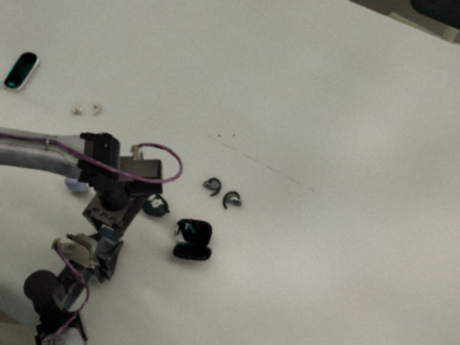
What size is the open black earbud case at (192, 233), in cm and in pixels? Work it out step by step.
Real span ≈ 9.1 cm
Opposite edges: (191, 260), (193, 219)
Span in the image = √((193 - 191)² + (260 - 219)²) = 41 px
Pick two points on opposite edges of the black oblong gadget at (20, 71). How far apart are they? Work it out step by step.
Real span ≈ 4.8 cm
Opposite edges: (13, 66), (28, 76)
Span in the image = √((28 - 13)² + (76 - 66)²) = 18 px
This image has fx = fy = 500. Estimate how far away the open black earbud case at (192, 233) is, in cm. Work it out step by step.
Depth = focal length · real span / span in the image = 500 · 9.1 / 41 = 111.0 cm
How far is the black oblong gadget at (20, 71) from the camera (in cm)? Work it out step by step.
Depth = focal length · real span / span in the image = 500 · 4.8 / 18 = 133.3 cm
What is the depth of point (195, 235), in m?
1.087
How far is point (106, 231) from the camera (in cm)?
106.2
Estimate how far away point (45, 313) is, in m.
0.888
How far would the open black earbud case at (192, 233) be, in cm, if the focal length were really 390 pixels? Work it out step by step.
Depth = focal length · real span / span in the image = 390 · 9.1 / 41 = 86.6 cm
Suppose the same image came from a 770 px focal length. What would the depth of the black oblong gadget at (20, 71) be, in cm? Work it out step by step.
Depth = focal length · real span / span in the image = 770 · 4.8 / 18 = 205.3 cm
